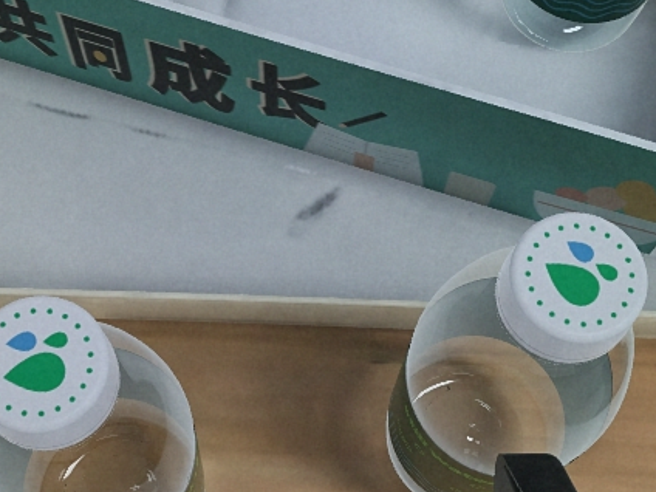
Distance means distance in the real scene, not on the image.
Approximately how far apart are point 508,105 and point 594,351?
0.512 ft

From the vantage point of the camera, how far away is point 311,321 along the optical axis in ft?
1.542

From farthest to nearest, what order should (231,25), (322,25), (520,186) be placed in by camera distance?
(322,25), (520,186), (231,25)

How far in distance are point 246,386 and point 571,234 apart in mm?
203

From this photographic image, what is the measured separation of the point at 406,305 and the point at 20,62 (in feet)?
0.619

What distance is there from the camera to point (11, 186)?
0.493 m

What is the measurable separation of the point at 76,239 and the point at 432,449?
0.184 metres

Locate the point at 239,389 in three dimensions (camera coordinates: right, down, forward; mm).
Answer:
(-33, 53, 464)

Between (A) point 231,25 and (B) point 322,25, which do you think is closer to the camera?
(A) point 231,25

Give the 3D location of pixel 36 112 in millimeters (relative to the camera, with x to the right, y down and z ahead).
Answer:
(-118, -54, 505)

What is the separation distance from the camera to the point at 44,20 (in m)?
0.469

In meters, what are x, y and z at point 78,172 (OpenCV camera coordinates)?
(-0.099, -0.029, 0.497)

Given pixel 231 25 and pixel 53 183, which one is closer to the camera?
pixel 231 25

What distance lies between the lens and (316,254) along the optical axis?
49.0cm

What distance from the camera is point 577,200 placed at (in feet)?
1.551

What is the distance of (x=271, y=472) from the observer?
45.4 cm

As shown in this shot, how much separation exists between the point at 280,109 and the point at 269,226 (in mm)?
48

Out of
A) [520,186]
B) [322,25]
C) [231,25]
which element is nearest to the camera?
[231,25]

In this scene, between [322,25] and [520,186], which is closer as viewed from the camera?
[520,186]

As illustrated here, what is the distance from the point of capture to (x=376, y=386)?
46.7 cm

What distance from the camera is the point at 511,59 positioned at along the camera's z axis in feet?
1.710

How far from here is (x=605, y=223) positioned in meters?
0.289
